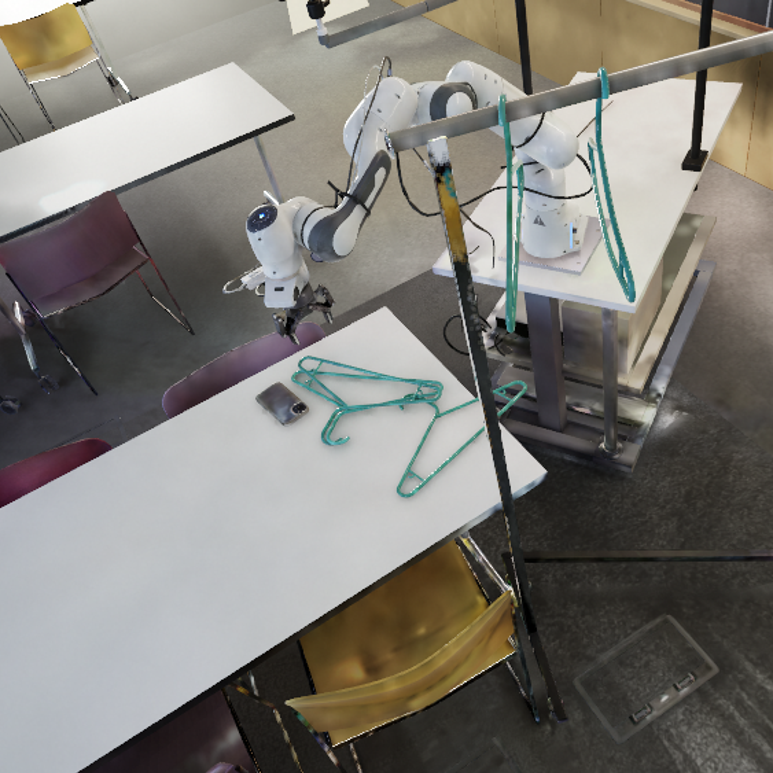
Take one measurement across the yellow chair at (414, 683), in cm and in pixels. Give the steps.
True size ≈ 50.6 cm
Opposite edges: (320, 745), (515, 619)
Apparent size = √((515 − 320)² + (745 − 619)²) = 232 px
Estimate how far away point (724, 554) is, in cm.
205.7
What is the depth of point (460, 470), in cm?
166.0
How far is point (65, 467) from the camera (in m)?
1.906
